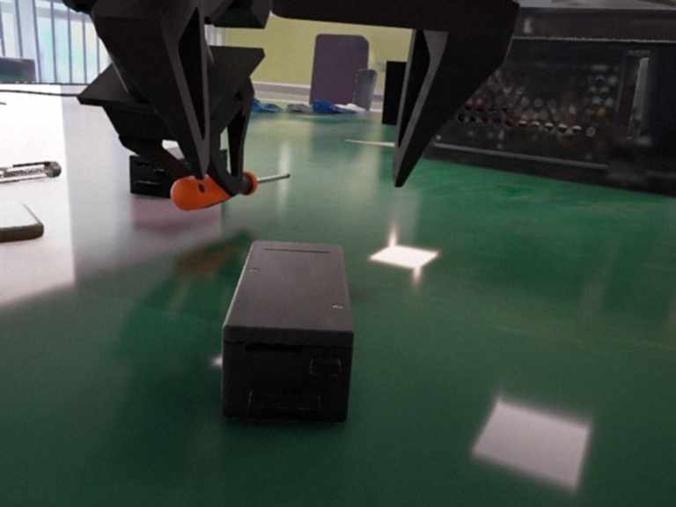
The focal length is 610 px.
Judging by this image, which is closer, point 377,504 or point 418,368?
point 377,504

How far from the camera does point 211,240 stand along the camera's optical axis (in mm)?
406

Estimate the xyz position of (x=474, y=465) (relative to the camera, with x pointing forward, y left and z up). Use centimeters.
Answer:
(18.9, -4.2, -6.6)

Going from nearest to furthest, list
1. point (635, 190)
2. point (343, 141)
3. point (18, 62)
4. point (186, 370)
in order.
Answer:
point (186, 370) < point (635, 190) < point (343, 141) < point (18, 62)

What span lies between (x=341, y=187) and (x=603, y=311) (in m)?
0.340

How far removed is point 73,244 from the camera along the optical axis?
378 millimetres

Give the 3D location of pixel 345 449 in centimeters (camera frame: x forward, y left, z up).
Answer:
(19.2, -0.2, -6.2)

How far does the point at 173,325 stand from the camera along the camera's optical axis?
0.273 metres

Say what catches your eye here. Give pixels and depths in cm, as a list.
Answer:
- crumpled blue cloth (335, 109): 167.1 cm
- orange screwdriver (185, 190): 40.6 cm
- small screwdriver (5, 172): 52.6 cm
- small dark box (282, 389): 20.0 cm

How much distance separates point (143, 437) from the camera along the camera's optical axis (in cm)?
19.1

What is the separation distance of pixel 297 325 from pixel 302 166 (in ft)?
1.823

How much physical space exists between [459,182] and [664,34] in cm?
59.2

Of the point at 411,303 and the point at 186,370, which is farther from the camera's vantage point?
the point at 411,303

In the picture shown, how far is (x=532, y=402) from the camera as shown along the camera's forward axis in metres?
0.228

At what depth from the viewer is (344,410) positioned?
0.669 ft

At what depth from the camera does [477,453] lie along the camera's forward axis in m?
0.195

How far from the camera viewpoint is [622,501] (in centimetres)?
17.7

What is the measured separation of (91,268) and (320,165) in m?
0.455
